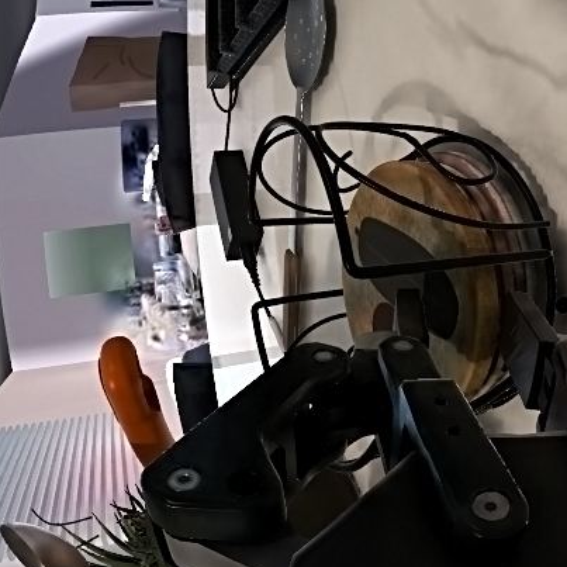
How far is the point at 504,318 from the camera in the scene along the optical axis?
0.158 metres

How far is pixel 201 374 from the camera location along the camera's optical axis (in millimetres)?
1149

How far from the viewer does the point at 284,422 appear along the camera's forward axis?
10.0 cm

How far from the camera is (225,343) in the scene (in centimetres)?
77.0

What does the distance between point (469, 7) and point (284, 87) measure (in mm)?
236

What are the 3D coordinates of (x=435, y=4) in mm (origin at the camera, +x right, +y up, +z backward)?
(64, 126, -207)

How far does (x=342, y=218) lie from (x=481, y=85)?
0.101 metres

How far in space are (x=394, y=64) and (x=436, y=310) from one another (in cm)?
14.3

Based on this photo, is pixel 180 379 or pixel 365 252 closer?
pixel 365 252

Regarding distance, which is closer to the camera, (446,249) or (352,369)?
(352,369)

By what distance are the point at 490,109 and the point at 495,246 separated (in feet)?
0.201

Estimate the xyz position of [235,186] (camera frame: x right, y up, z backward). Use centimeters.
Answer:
(-4.9, 9.6, -52.0)

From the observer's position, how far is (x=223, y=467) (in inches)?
3.27

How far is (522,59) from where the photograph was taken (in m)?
0.164

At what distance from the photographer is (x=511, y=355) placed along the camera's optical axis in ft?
0.482

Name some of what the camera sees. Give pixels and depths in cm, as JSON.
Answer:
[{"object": "black looping wire", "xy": [329, 179], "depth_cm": 14.0}]

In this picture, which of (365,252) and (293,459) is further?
(365,252)

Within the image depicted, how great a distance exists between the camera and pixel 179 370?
1.130 metres
